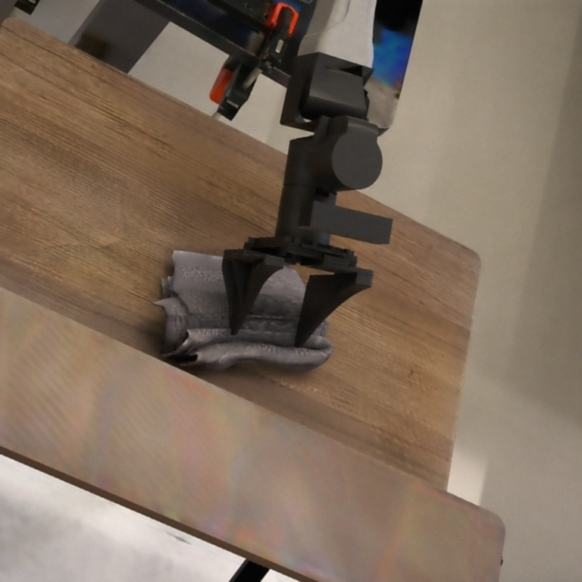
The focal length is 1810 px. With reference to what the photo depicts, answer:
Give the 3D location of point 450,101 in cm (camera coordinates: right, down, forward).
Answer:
(28.7, -34.0, 326.2)

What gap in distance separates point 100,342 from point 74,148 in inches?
12.37

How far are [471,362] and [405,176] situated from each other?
1.143ft

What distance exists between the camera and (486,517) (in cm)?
181.7

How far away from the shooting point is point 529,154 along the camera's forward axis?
3308 millimetres

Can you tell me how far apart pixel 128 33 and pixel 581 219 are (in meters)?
1.319

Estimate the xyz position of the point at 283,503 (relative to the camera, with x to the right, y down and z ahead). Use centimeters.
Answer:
(-0.7, 20.0, 170.5)

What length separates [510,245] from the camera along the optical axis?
10.453ft

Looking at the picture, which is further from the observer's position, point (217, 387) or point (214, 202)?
point (214, 202)

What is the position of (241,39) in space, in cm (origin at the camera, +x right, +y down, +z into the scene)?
(-5.7, -28.9, 208.9)

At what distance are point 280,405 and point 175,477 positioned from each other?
27.2 centimetres

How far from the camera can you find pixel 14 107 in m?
1.898

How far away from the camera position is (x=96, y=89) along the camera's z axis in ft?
6.437

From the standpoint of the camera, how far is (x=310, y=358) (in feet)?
6.250

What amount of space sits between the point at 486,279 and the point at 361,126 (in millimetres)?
1387

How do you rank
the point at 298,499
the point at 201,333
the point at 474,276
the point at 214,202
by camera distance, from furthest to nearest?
the point at 474,276 > the point at 214,202 > the point at 201,333 > the point at 298,499

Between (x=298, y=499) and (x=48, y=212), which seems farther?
(x=48, y=212)

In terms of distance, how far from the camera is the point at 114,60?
2.268 meters

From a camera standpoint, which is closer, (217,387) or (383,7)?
(217,387)

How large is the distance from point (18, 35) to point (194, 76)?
1.056m

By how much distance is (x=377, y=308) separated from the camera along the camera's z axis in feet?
6.663

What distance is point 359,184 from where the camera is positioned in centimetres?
176.9

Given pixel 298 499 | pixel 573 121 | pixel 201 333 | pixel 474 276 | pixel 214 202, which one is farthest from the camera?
pixel 573 121
